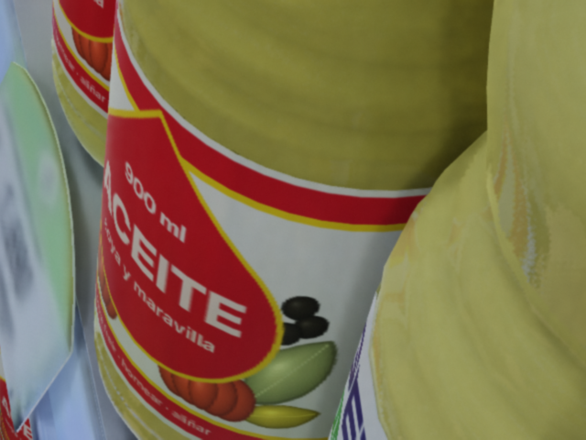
Operator: The surface at <543, 96> to the surface at <105, 62>, how far? (Unit: centimetres) A rough figure will do.
Robot: The vector from the surface at <543, 96> to the surface at <105, 62> has a length of 20 centimeters.
Operator: Depth to the surface at <456, 338>, please. (Unit: centimetres) A rough figure will do.
Robot: In this image, the depth of the surface at <456, 338> is roughly 19 centimeters.
Operator: Distance of the surface at <114, 296> from the lens? (Unit: centimetres) A rough figure will do.
Robot: The estimated depth of the surface at <114, 296> from the camera is 30 centimeters.
Operator: What is the depth value of the surface at <105, 62>? (Unit: centimetres) A rough figure will do.
Robot: The surface at <105, 62> appears at a camera distance of 34 centimeters.
Operator: I'm wondering how far the surface at <114, 296> is from the surface at <294, 344>. (Unit: centimetres) A rough figure will do.
Robot: Between the surface at <294, 344> and the surface at <114, 296>, the distance is 4 centimeters.
Operator: depth from camera for the surface at <80, 123>
(Unit: centimetres) A rough figure will do.
Robot: Judging by eye, the surface at <80, 123> is 36 centimeters from the camera.
Operator: What's the depth to the surface at <543, 96>? (Unit: centimetres) A rough figure will do.
Robot: From the lens, the surface at <543, 96> is about 16 centimeters away.
